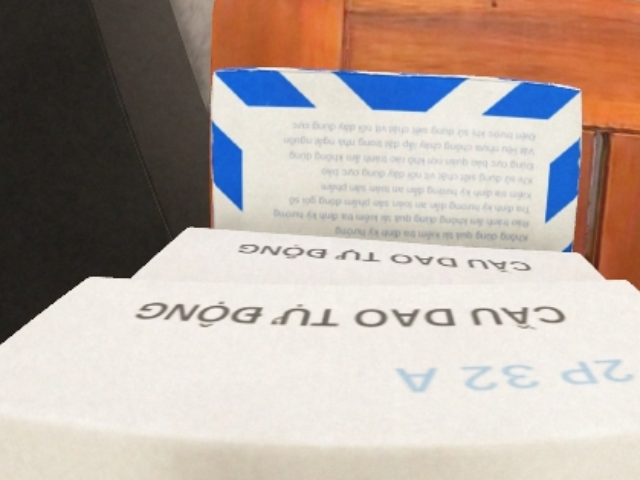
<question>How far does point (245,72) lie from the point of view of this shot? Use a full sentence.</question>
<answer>The z-distance from the camera to point (245,72) is 11.8 centimetres.</answer>
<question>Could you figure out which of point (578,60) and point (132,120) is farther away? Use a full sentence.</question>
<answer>Comparing point (578,60) with point (132,120), the object at greater depth is point (132,120).</answer>
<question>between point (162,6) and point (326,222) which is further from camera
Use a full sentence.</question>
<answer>Of the two, point (162,6) and point (326,222), the farther is point (162,6).</answer>
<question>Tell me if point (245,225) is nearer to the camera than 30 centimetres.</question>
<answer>yep</answer>
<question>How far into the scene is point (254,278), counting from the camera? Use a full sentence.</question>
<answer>The distance between the lens and point (254,278) is 8.7 centimetres.</answer>
